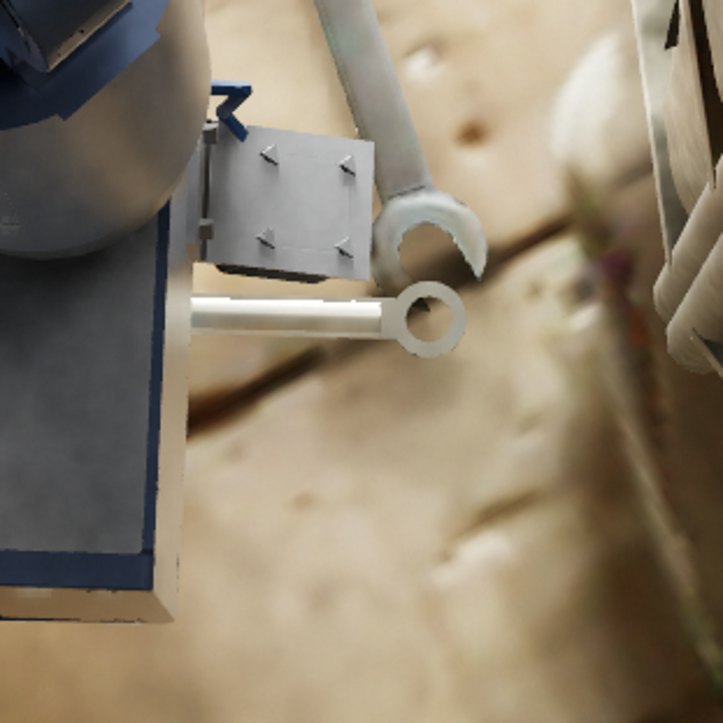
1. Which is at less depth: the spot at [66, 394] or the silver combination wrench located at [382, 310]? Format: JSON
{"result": "spot at [66, 394]"}
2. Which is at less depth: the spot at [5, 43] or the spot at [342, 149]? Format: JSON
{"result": "spot at [5, 43]"}
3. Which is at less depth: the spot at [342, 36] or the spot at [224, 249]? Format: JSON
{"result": "spot at [224, 249]"}
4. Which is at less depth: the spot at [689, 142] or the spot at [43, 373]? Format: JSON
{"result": "spot at [43, 373]"}
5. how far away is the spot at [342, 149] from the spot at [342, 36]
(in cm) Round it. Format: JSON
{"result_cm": 12}
